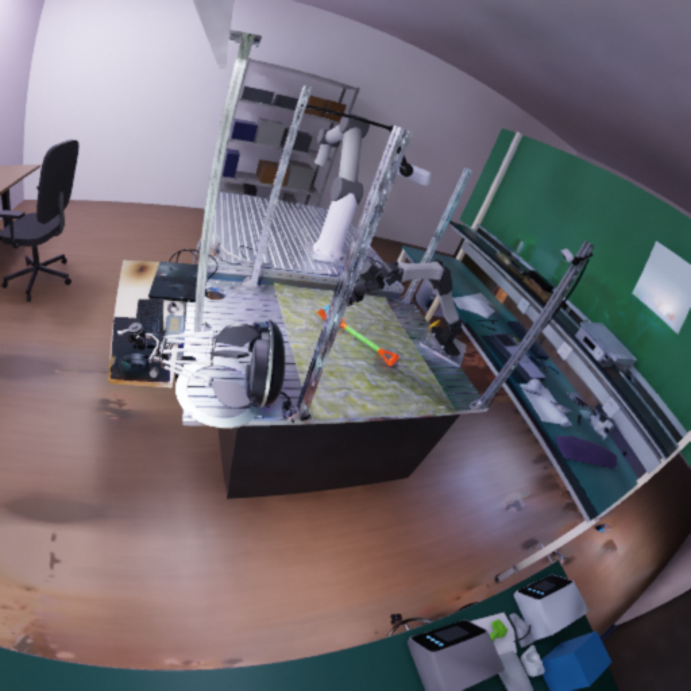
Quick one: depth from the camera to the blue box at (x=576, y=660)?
It's 51.2 cm away.
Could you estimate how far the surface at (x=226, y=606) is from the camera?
Roughly 112.6 cm from the viewpoint.
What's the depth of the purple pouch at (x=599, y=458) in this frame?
Depth: 140.1 cm.
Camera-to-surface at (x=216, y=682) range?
That's 45.4 cm.
